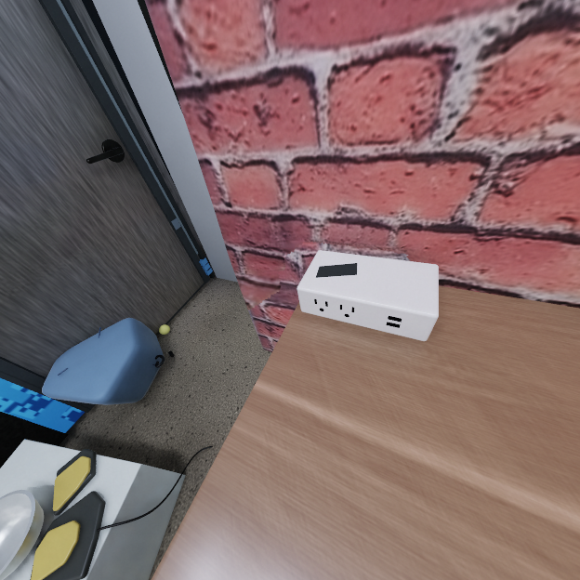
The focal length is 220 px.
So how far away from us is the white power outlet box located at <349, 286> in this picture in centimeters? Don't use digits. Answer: twenty-three centimetres
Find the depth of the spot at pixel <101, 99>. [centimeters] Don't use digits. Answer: one hundred two centimetres
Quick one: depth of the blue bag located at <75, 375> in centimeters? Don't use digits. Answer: ninety-five centimetres
